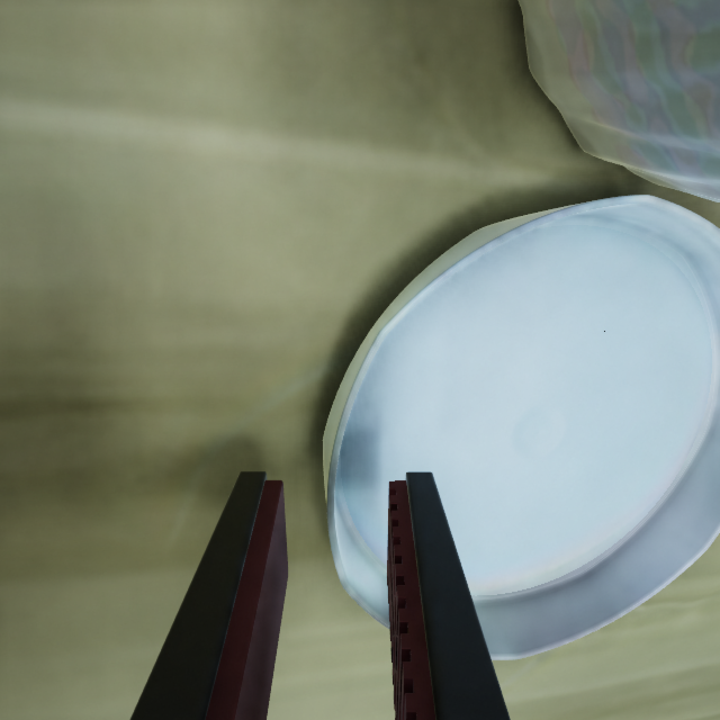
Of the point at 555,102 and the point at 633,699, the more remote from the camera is the point at 633,699.
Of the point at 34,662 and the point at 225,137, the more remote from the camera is the point at 34,662.
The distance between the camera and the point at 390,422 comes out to 5.2 in.
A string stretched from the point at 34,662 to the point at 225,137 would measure 4.6 in.
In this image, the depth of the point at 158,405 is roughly 4.7 in.
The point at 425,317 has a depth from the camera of 4.9 in.
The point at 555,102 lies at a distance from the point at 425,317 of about 1.8 in.
